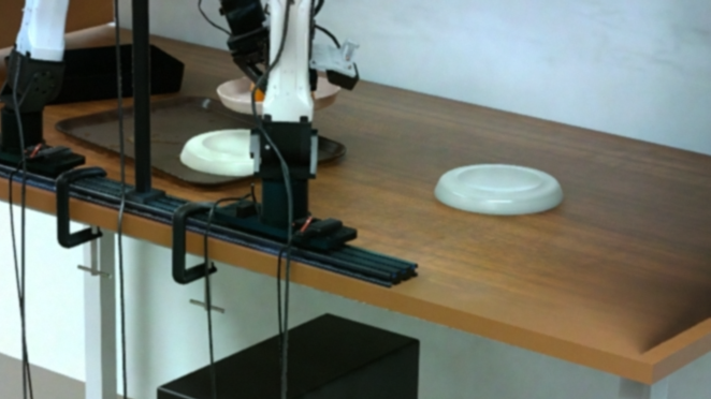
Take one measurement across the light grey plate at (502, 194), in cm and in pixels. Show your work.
Actual size ≈ 17.9 cm
Opposite edges: (435, 189), (561, 189)
Apparent size = 561 - 435 = 126 px
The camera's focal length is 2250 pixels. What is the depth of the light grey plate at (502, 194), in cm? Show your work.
Depth = focal length × actual size / apparent size = 2250 × 17.9 / 126 = 319.6 cm
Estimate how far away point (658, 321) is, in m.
2.753
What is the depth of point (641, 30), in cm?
345.8
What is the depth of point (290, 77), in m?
2.914
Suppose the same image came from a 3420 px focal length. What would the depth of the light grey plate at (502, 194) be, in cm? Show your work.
Depth = focal length × actual size / apparent size = 3420 × 17.9 / 126 = 485.9 cm
